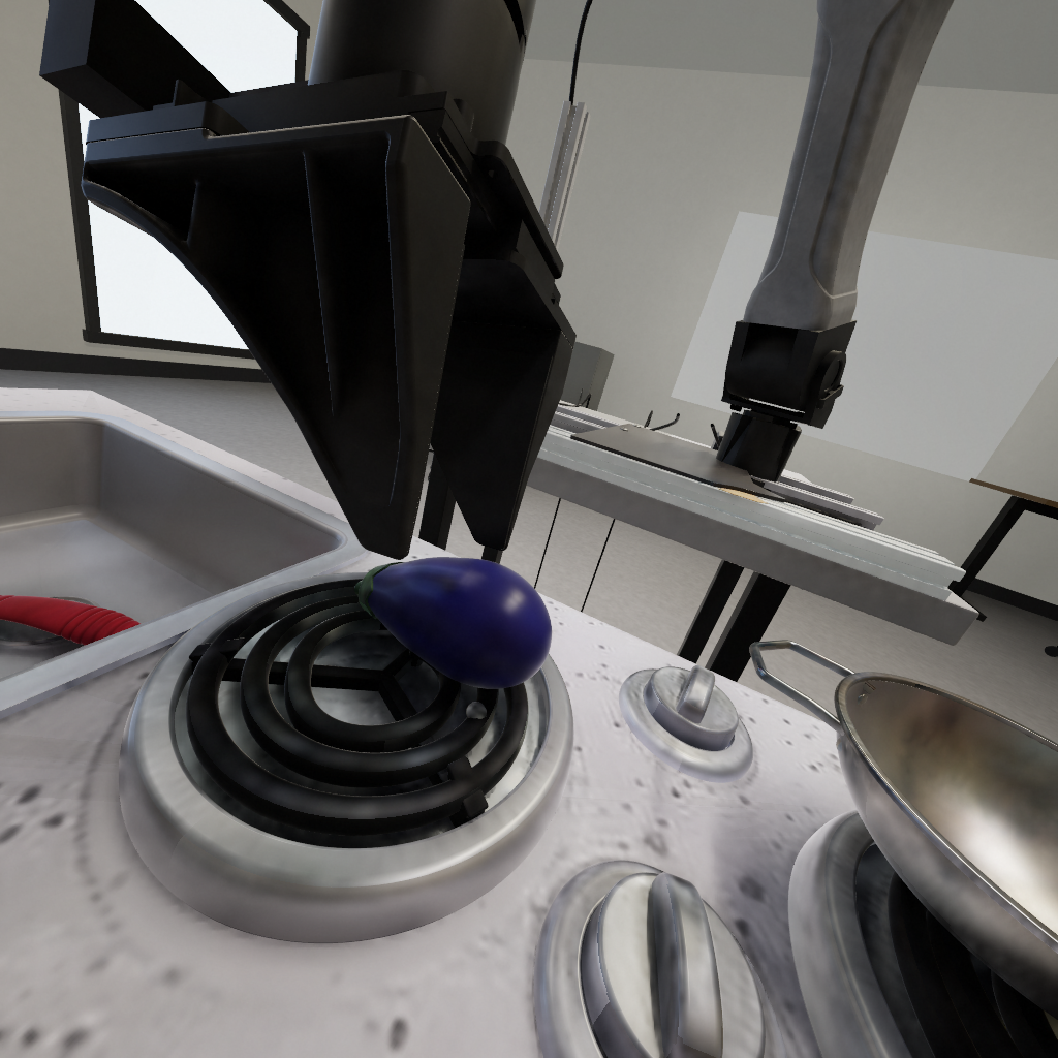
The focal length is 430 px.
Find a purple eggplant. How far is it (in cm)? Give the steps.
Location: (489, 624)
Edge pixels: (423, 660), (494, 562)
Span in pixels = sqrt((494 - 423)^2 + (660 - 562)^2) = 121 px
Actual span: about 3.7 cm
Depth = focal length * actual span / span in pixels = 430 * 3.7 / 121 = 13.1 cm
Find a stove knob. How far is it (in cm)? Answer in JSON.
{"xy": [682, 701], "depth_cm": 16.5}
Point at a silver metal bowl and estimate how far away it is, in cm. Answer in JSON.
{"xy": [906, 764], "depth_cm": 14.2}
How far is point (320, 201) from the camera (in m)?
0.084
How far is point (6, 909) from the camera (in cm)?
8.3
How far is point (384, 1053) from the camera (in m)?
0.079
